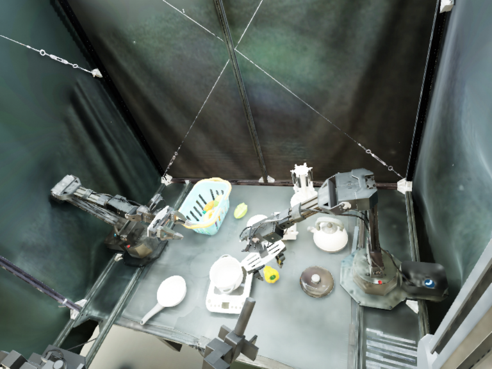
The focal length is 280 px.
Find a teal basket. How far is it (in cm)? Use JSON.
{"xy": [191, 200], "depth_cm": 126.6}
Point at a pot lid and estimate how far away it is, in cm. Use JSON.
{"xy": [323, 282], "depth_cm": 94.2}
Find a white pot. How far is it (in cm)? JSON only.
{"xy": [220, 274], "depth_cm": 103.5}
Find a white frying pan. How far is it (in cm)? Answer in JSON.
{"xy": [174, 286], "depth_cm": 108.2}
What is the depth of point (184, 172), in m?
1.511
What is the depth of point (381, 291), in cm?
84.0
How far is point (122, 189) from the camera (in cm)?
131.2
